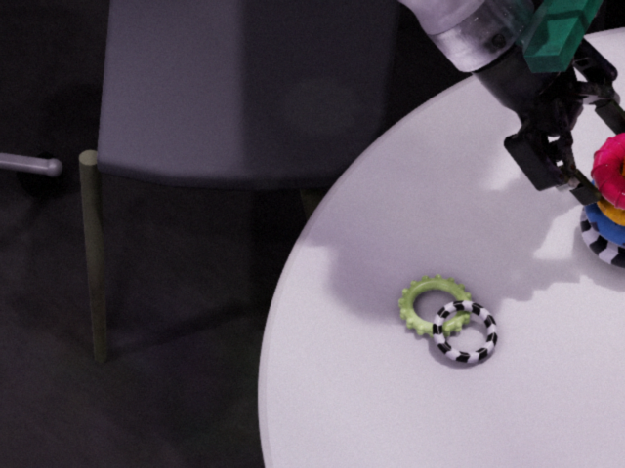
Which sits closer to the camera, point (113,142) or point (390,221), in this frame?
Point (390,221).

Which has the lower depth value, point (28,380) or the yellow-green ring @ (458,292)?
The yellow-green ring @ (458,292).

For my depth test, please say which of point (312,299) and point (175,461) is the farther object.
Point (175,461).

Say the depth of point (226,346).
Roughly 3.43 m.

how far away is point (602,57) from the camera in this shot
Roughly 2.12 m.

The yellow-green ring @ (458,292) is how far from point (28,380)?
Roughly 1.41 m.

